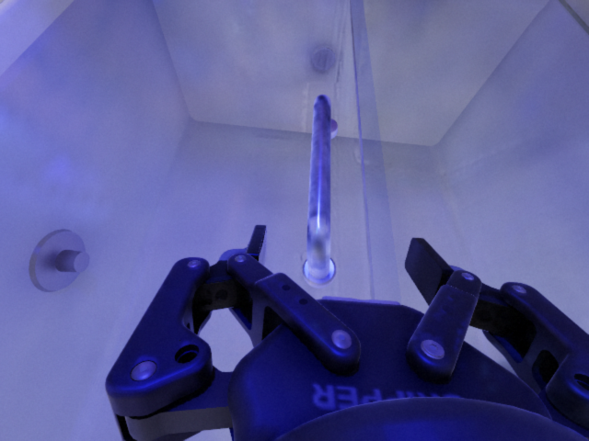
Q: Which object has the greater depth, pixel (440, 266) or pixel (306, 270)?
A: pixel (306, 270)
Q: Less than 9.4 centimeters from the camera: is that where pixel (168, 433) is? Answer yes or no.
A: yes
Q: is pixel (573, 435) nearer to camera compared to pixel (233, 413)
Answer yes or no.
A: yes
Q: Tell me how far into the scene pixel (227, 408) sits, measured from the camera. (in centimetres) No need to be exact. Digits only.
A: 7
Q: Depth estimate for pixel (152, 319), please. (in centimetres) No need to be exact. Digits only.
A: 8
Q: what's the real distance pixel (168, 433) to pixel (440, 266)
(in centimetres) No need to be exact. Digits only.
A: 12
